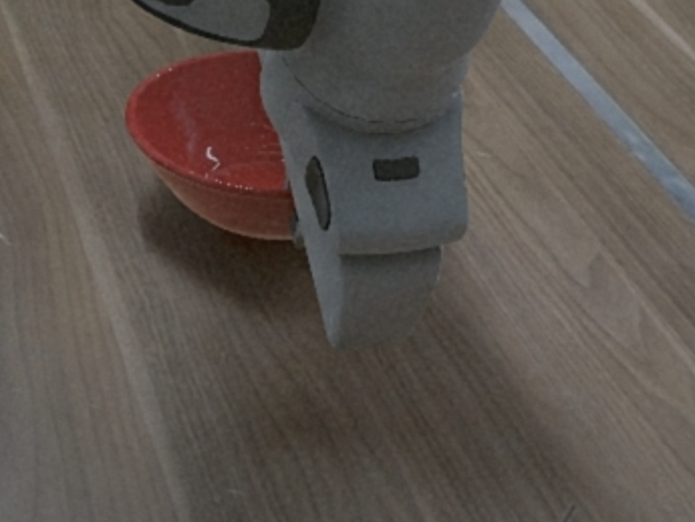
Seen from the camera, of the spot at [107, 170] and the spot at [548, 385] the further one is the spot at [107, 170].
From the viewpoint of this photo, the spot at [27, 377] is 91.3 cm away.
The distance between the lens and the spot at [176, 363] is 93.3 cm.
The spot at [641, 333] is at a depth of 99.1 cm.
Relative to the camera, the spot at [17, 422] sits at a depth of 88.3 cm.
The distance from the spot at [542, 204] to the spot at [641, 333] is 13.6 cm.
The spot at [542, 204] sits 109.9 cm from the camera.
